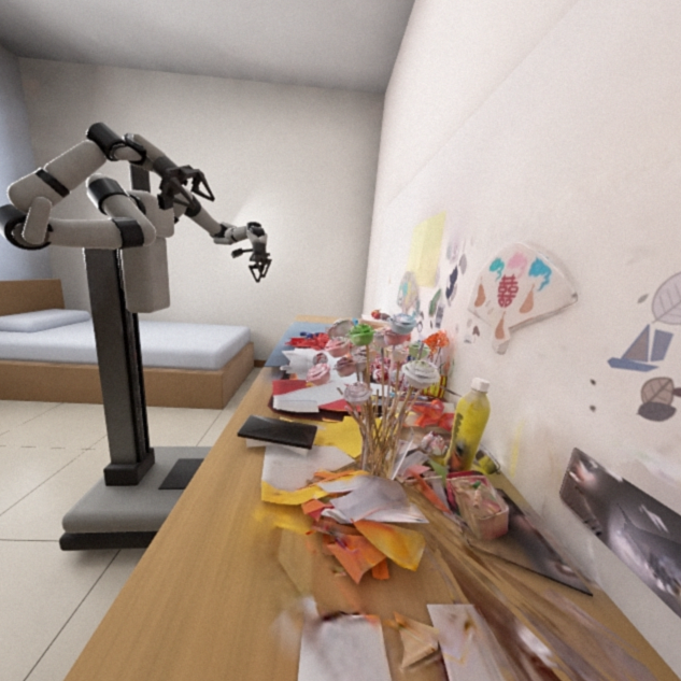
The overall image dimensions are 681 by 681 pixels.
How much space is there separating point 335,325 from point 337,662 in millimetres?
450

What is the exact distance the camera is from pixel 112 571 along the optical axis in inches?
41.99

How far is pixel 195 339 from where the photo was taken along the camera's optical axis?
247.3 centimetres

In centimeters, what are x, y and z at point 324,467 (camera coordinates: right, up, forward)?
(-3.2, -24.9, 56.9)

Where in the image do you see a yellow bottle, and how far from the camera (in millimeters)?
(468, 431), 554 millimeters

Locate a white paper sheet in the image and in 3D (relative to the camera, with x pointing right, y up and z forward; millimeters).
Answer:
(310, 405), at (-78, -168, 750)

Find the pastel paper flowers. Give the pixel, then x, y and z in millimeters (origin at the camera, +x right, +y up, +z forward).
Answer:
(377,435), at (68, -180, 551)

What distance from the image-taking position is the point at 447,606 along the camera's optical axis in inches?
13.55

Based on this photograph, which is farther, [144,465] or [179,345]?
[179,345]

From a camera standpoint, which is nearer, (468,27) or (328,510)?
(328,510)

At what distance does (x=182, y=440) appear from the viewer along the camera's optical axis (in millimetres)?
1876

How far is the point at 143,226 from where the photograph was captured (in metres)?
0.886

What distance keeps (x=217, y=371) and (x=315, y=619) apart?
2.167m

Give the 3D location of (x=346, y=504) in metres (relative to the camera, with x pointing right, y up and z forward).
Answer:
(0.009, -0.242, 0.432)

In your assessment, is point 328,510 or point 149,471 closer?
point 328,510

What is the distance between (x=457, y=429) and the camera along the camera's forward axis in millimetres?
572

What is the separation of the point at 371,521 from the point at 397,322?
0.290 m

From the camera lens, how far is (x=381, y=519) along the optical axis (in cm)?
41.8

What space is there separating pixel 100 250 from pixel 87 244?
0.291 meters

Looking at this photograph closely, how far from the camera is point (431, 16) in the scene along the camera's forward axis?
1417 mm
